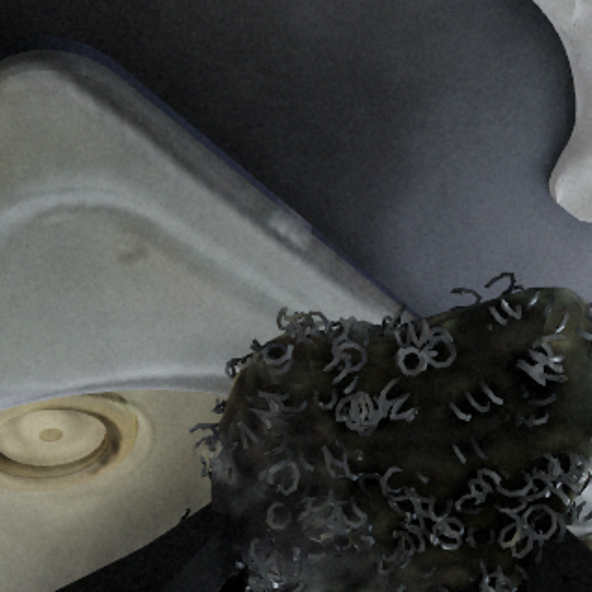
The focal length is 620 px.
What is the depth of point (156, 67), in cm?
10.4
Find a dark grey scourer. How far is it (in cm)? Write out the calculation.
Pixel: (433, 431)
Edges: (230, 533), (591, 478)
Span in the image = sqrt((591 - 230)^2 + (533 - 478)^2) = 365 px
Actual span ≈ 5.2 cm
Depth = focal length * actual span / span in the image = 620 * 5.2 / 365 = 8.8 cm
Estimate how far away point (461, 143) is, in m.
0.135
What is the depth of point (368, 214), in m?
0.140
